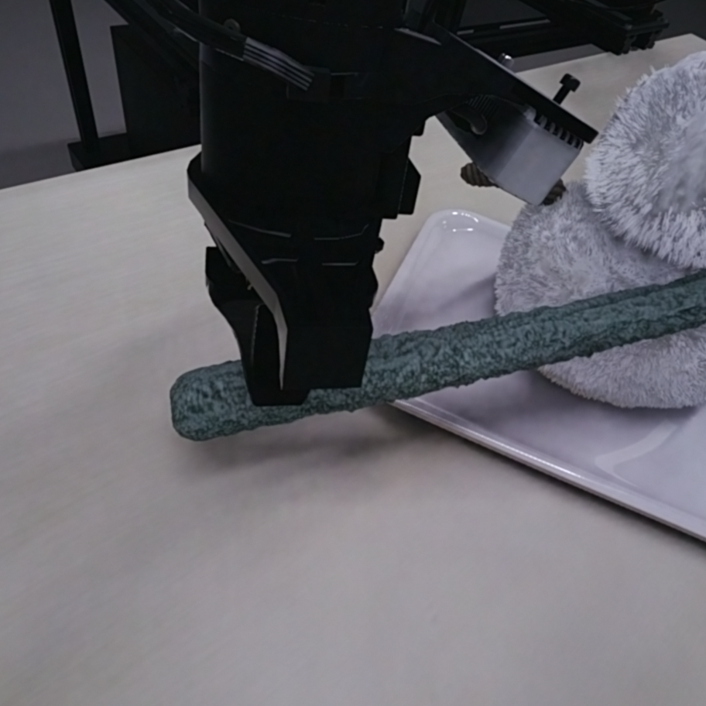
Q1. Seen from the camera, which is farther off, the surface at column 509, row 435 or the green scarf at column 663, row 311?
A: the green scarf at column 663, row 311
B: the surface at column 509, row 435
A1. B

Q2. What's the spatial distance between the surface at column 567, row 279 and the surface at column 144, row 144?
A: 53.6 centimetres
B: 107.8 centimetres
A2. B

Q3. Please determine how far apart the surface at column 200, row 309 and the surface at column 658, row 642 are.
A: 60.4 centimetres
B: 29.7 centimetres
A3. B

